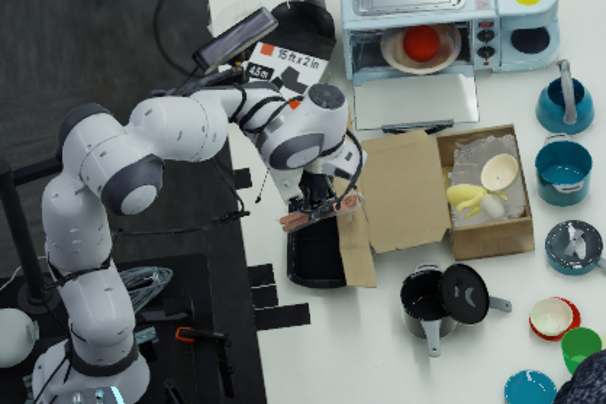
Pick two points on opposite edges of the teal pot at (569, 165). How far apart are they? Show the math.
Real size ≈ 11.1 cm
Opposite edges: (535, 170), (591, 170)
Size in the image = 591 - 535 = 56 px
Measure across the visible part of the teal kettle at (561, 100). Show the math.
Real size ≈ 11.9 cm
Opposite edges: (537, 118), (585, 85)
Size in the image = √((585 - 537)² + (118 - 85)²) = 58 px
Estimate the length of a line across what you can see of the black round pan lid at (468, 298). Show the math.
Real size ≈ 12.1 cm
Opposite edges: (442, 274), (486, 315)
Size in the image = √((486 - 442)² + (315 - 274)²) = 60 px
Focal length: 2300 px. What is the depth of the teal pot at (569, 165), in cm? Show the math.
Depth = focal length · real size / size in the image = 2300 · 11.1 / 56 = 455.9 cm
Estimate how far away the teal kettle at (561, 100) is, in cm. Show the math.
Depth = focal length · real size / size in the image = 2300 · 11.9 / 58 = 471.9 cm
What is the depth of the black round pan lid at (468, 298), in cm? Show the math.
Depth = focal length · real size / size in the image = 2300 · 12.1 / 60 = 463.8 cm
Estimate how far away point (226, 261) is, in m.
5.478
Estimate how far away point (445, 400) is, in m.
4.346
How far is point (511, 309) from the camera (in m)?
4.450
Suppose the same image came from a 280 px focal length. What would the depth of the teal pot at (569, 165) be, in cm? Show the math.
Depth = focal length · real size / size in the image = 280 · 11.1 / 56 = 55.5 cm
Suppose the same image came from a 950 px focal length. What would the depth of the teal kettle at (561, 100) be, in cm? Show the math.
Depth = focal length · real size / size in the image = 950 · 11.9 / 58 = 194.9 cm
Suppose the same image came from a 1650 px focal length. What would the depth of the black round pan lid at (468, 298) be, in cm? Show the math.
Depth = focal length · real size / size in the image = 1650 · 12.1 / 60 = 332.8 cm
